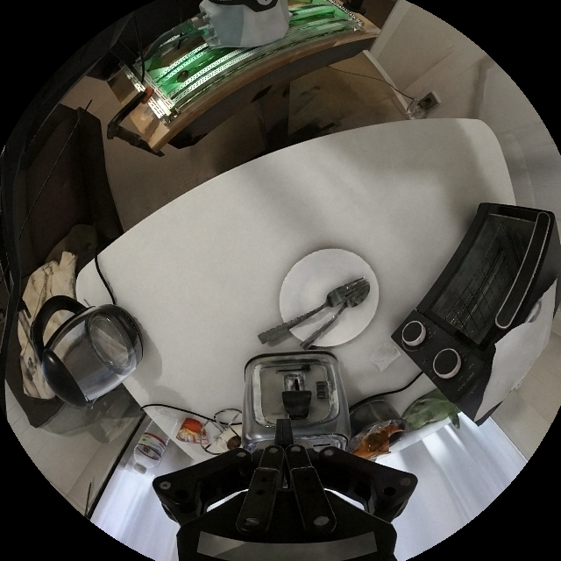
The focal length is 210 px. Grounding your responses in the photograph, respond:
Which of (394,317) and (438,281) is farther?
(394,317)

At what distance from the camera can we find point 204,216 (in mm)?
324

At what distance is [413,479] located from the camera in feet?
0.171

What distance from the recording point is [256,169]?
30.7cm

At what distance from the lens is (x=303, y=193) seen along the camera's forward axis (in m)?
0.316

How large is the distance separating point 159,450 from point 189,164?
4.045 feet

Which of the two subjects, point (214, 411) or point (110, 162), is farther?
point (110, 162)

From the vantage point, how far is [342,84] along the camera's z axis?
2.744 feet

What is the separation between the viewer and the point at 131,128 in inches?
34.73

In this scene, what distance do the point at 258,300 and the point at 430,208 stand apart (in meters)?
0.368

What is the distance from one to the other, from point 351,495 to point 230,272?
0.331 meters

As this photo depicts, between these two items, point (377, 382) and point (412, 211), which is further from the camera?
point (377, 382)

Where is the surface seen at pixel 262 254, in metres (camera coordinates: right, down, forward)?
(-0.029, -0.042, 0.339)

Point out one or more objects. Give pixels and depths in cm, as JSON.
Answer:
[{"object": "clear water bottle", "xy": [154, 447], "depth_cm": 30.7}, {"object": "white paper towel", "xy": [508, 350], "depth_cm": 14.0}, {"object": "orange packet", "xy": [380, 436], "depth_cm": 29.7}, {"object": "black glass kettle", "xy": [106, 338], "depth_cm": 26.7}, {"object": "white plate", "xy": [297, 298], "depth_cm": 34.9}, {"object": "silver spoon", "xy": [354, 299], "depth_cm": 35.0}]

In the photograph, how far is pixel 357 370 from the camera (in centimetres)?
39.3

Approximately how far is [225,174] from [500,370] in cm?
50.0

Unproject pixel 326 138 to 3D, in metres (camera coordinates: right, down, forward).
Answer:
(0.077, -0.238, 0.292)

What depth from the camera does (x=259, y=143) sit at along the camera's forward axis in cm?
94.4
